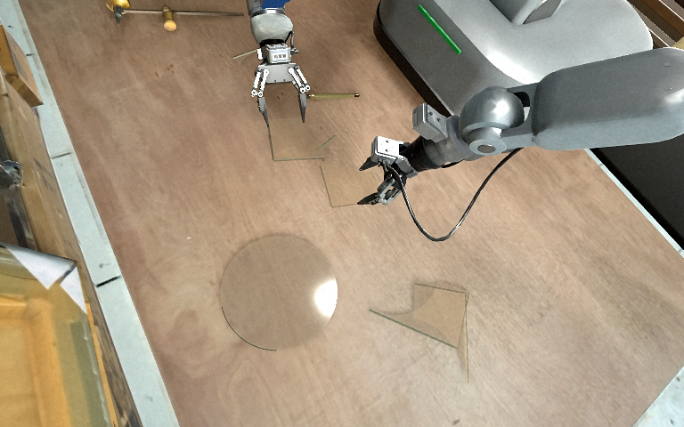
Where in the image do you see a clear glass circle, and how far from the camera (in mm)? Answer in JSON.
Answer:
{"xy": [273, 293], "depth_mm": 676}

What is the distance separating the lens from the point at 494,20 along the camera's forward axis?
75.2 cm

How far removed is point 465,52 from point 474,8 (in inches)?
3.95

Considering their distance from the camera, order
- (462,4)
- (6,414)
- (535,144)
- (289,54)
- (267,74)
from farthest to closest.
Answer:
(462,4) → (267,74) → (289,54) → (535,144) → (6,414)

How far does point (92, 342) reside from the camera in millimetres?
490

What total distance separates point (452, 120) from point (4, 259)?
0.643 meters

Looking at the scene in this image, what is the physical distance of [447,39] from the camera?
30.47 inches

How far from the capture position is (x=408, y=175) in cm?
64.4

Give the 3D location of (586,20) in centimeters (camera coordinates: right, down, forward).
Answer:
(57.7, -45.7, 82.3)

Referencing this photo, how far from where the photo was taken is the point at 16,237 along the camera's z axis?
0.502 metres

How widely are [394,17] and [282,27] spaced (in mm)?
353

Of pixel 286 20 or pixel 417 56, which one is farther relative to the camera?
pixel 417 56

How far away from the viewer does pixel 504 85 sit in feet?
2.384

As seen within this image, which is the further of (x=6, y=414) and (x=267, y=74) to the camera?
(x=267, y=74)

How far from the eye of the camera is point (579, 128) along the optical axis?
1.442 feet

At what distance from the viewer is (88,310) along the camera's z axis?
511 mm

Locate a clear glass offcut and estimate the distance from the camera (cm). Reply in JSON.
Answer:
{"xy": [287, 134], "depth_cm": 74.3}

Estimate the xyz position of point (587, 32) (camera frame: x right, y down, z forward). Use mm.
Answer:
(563, -416, 800)
